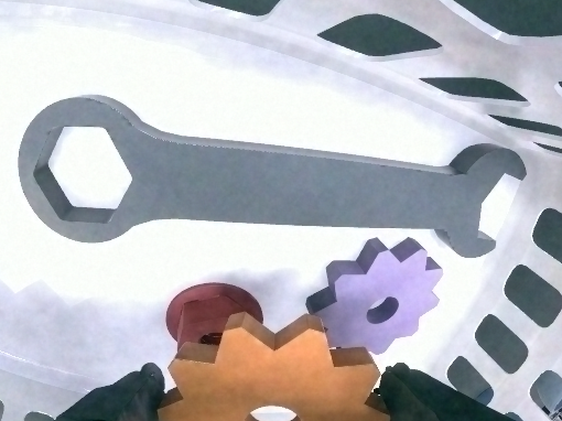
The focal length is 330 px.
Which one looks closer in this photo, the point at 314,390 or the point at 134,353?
the point at 314,390

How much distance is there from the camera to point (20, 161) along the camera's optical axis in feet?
0.213

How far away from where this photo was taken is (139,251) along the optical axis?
9.3 centimetres

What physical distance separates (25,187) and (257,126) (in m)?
0.065

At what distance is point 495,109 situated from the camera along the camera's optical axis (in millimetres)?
63

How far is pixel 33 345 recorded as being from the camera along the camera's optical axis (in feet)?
0.330

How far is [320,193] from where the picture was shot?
0.085 metres

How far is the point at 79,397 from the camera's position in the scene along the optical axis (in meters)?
0.109

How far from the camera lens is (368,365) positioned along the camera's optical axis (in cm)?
6.2

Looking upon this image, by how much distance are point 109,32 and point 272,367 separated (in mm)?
85

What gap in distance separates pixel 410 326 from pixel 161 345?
0.314ft

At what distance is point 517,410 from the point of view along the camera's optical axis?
0.093 m

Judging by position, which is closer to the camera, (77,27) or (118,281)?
(77,27)

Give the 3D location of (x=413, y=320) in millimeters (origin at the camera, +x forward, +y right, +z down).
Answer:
(118, 52, 44)

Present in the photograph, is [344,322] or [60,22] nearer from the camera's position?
[60,22]

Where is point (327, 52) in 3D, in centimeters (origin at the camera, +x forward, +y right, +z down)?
(6.7, 1.0, -3.5)

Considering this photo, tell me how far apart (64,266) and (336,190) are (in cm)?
8.7
